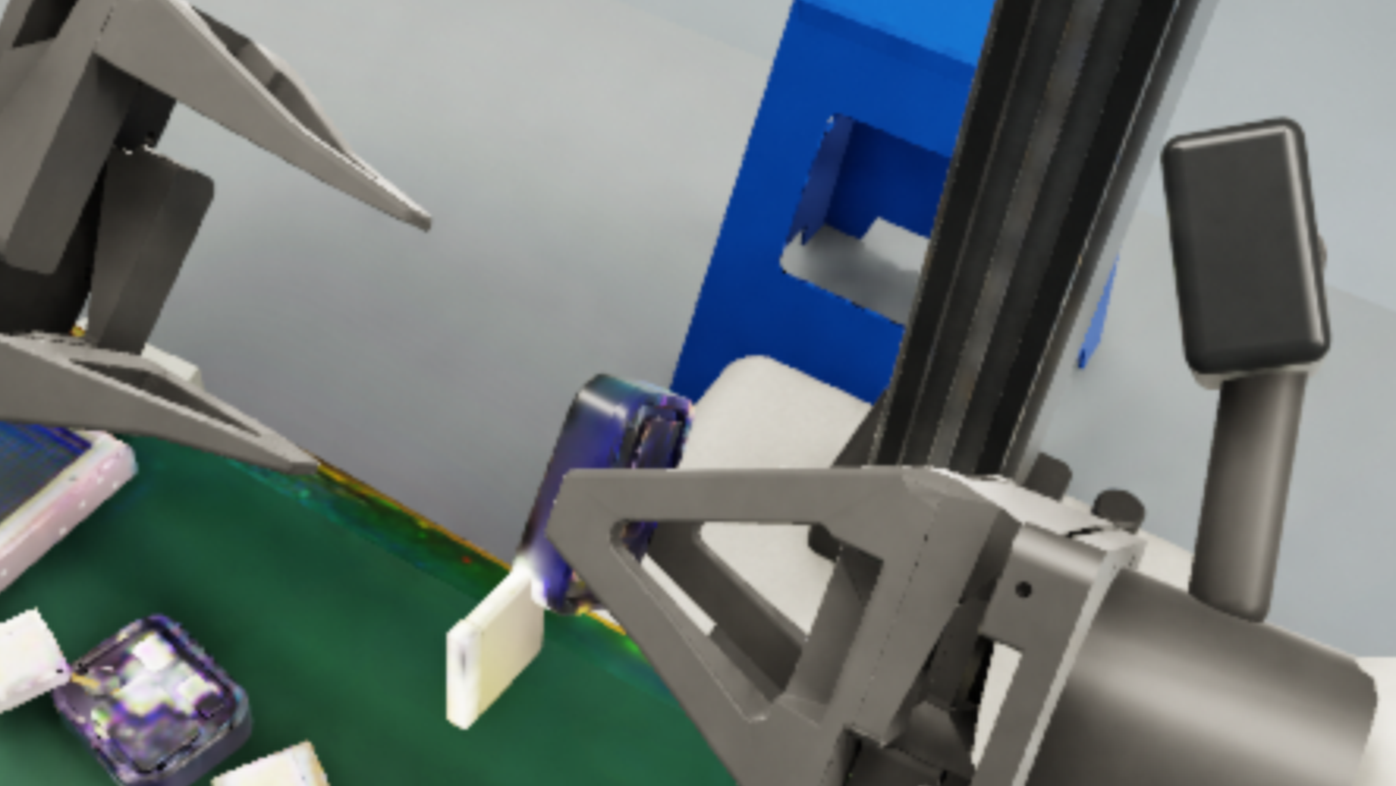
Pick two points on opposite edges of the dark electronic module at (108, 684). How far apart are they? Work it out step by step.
Actual size ≈ 7.8 cm
Edge pixels: (0, 624), (231, 754)
Size in the image = sqrt((231 - 0)^2 + (754 - 624)^2) = 265 px
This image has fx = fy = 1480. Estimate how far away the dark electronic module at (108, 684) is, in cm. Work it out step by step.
Depth = focal length * actual size / size in the image = 1480 * 7.8 / 265 = 43.6 cm
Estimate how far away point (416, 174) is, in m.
1.78
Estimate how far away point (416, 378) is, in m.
1.55
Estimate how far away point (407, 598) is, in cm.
45.9
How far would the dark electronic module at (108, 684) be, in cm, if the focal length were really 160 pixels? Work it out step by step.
Depth = focal length * actual size / size in the image = 160 * 7.8 / 265 = 4.7 cm
